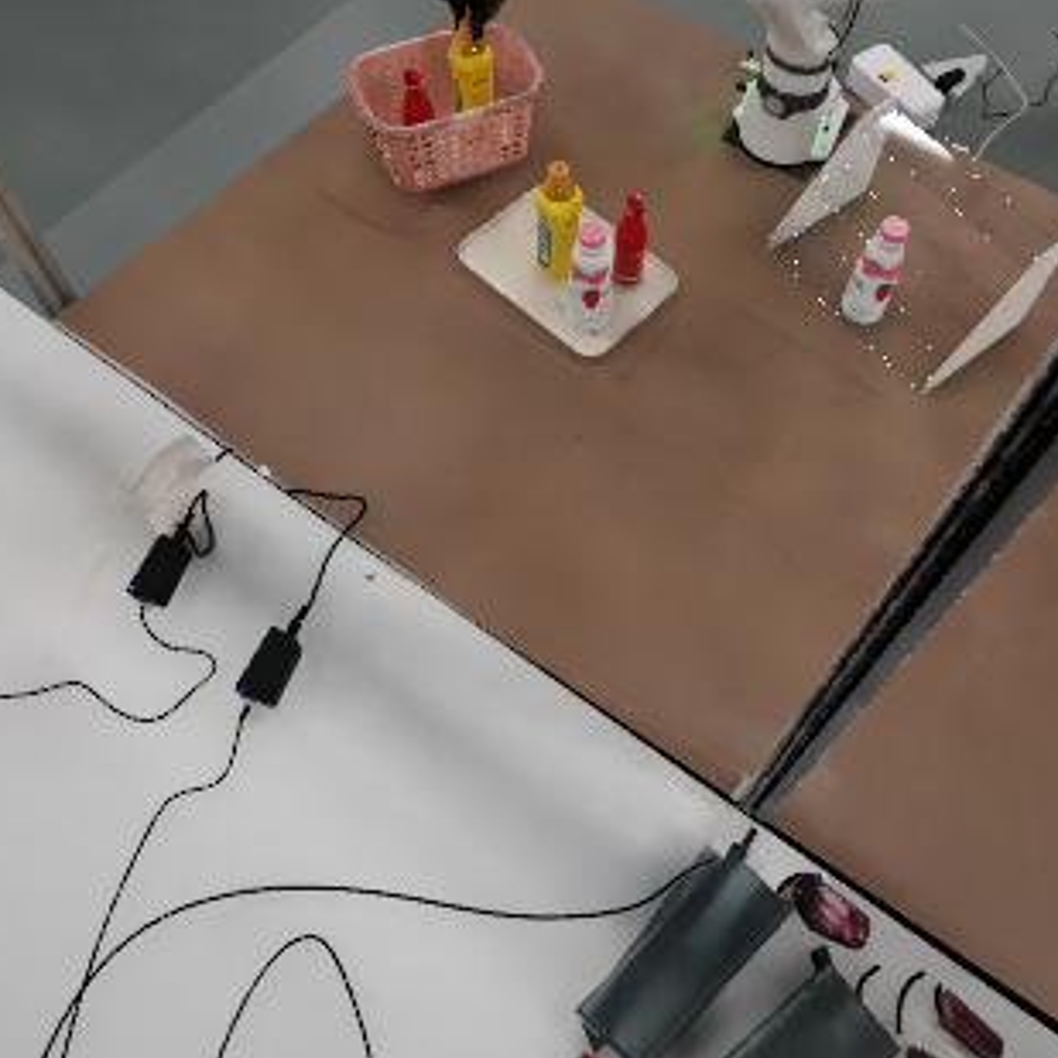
Q: What's the actual width of the transparent rack?
A: approx. 1.3 ft
